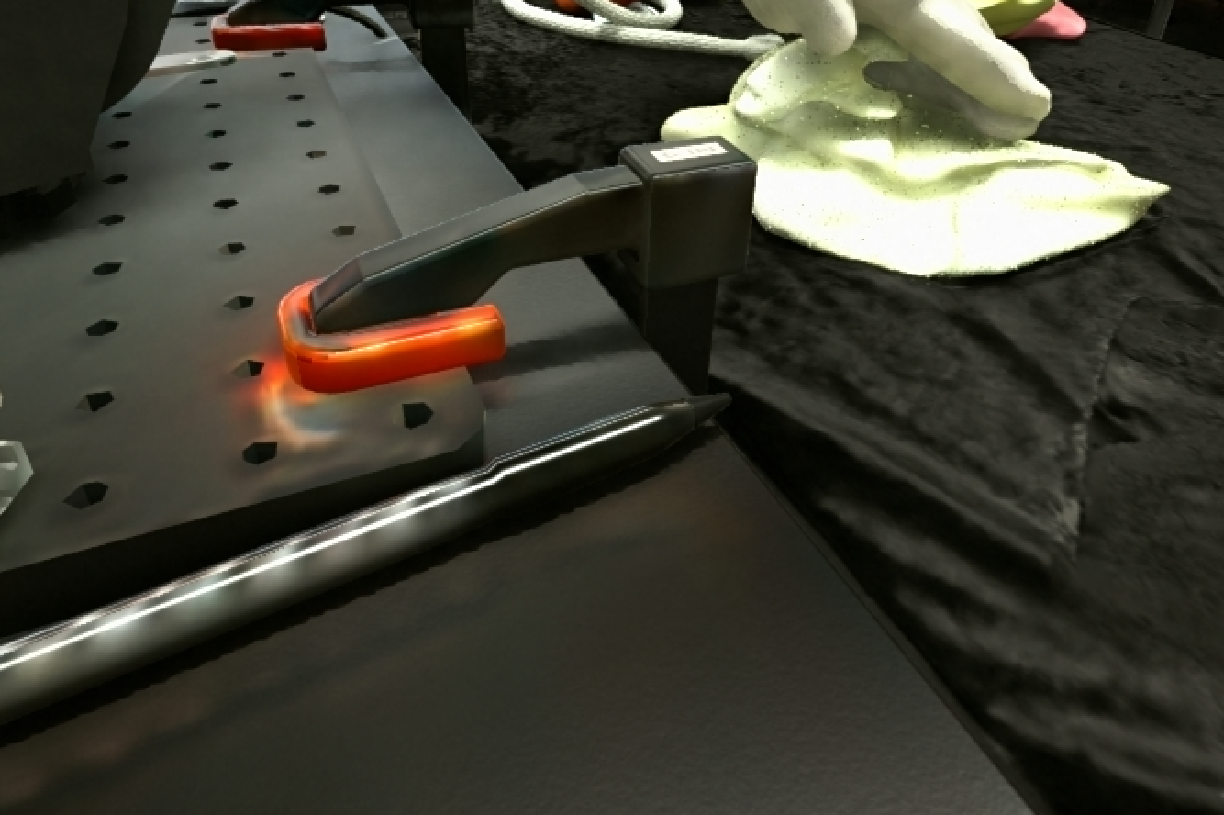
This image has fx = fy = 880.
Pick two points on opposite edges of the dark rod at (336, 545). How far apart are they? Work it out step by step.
Physical size: about 1.0 cm
Opposite edges: (327, 521), (351, 581)
Apparent size = sqrt((351 - 327)^2 + (581 - 521)^2) = 65 px
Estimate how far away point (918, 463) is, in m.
0.266
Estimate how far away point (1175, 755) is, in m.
0.191
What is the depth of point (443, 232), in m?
0.173
